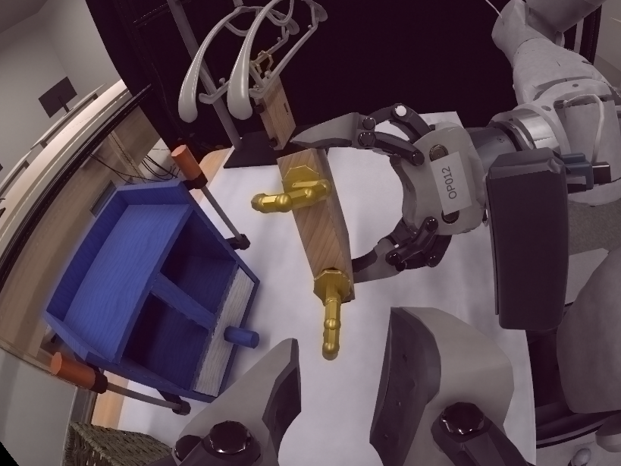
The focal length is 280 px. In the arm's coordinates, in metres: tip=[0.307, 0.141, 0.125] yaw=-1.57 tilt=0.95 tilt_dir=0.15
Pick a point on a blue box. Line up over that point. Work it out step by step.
Blue box: pixel (174, 269)
Spot straight below the gripper: (378, 393)
Gap right in the image ≈ -0.240 m
Gap up in the image ≈ 0.132 m
Image right, in the arm's axes = (cos(yaw), sin(yaw)) = (cos(-1.57), sin(-1.57)) = (0.001, -1.000)
Image up, in the arm's axes = (-sin(yaw), cos(yaw)) = (1.000, 0.001)
Move = gap right * image right + gap up * image up = -0.240 * (0.001, -1.000) + 0.132 * (1.000, 0.001) = (0.132, 0.240) m
Target = tip + move = (0.307, 0.141) + (0.132, 0.240) = (0.439, 0.381) m
Distance to move = sqrt(0.132^2 + 0.240^2) = 0.274 m
Lined up to begin with (within 0.02 m)? 0.274 >= 0.02, so no
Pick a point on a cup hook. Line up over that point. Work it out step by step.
Cup hook: pixel (327, 288)
Spot straight below the gripper: (378, 393)
Gap right in the image ≈ -0.010 m
Gap up in the image ≈ 0.038 m
Image right, in the arm's axes = (cos(yaw), sin(yaw)) = (cos(-1.57), sin(-1.57)) = (0.001, -1.000)
Image up, in the arm's axes = (-sin(yaw), cos(yaw)) = (1.000, 0.001)
Move = gap right * image right + gap up * image up = -0.010 * (0.001, -1.000) + 0.038 * (1.000, 0.001) = (0.038, 0.010) m
Target = tip + move = (0.307, 0.141) + (0.038, 0.010) = (0.345, 0.151) m
Distance to move = sqrt(0.038^2 + 0.010^2) = 0.039 m
Lined up to begin with (within 0.02 m)? 0.039 >= 0.02, so no
